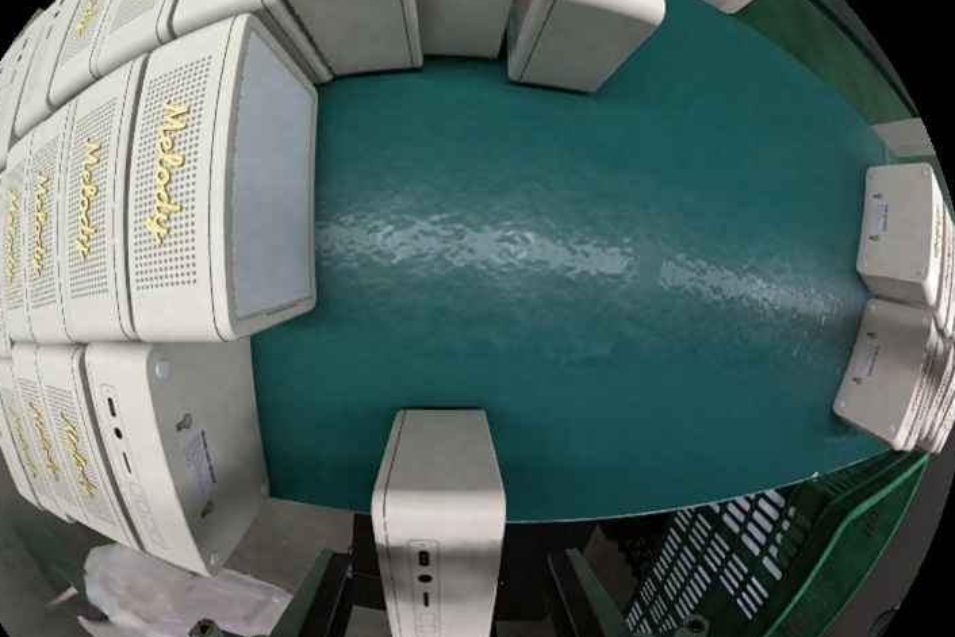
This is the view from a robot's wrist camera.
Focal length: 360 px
**Question:** Is the surface at (557, 35) leftward or rightward of the gripper?
**Answer:** right

**Question:** How far off are the gripper fingertips from the surface at (451, 7) (cm)?
**Answer:** 25.2 centimetres

**Question:** Robot, how far are your fingertips from the surface at (202, 457) (cm)?
**Answer:** 13.7 centimetres

**Question:** What distance separates the surface at (557, 35) from the camera (cm)?
**Answer:** 12.0 centimetres

**Question:** If I want the jaws centered on the surface at (557, 35) vertically in the wrist view, how far up or down do I go (cm)?
**Answer:** up 23.3 centimetres

